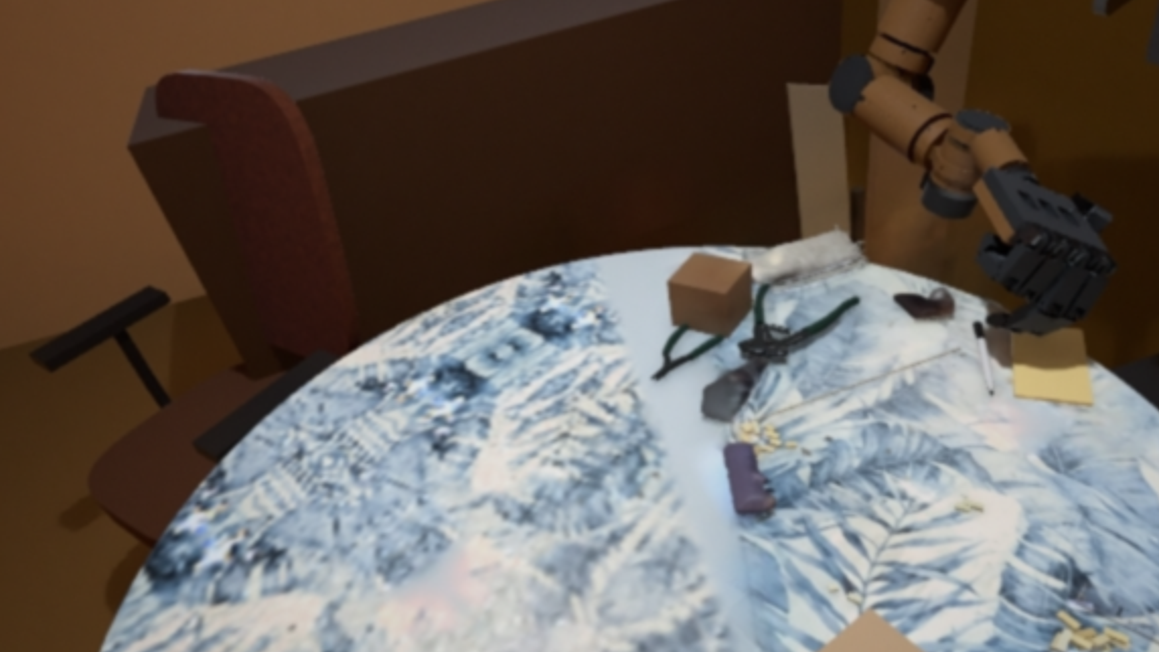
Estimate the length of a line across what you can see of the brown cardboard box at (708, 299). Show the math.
Physical span ≈ 11.0 cm
Opposite edges: (702, 331), (717, 257)
Span in pixels = √((717 - 702)² + (331 - 257)²) = 76 px
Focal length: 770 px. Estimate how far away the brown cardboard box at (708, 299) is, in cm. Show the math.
Distance = focal length × physical span / span in pixels = 770 × 11.0 / 76 = 111.4 cm
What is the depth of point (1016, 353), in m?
0.97
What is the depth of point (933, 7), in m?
1.20
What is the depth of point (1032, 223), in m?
0.85
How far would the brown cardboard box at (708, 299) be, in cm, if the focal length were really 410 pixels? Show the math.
Distance = focal length × physical span / span in pixels = 410 × 11.0 / 76 = 59.3 cm
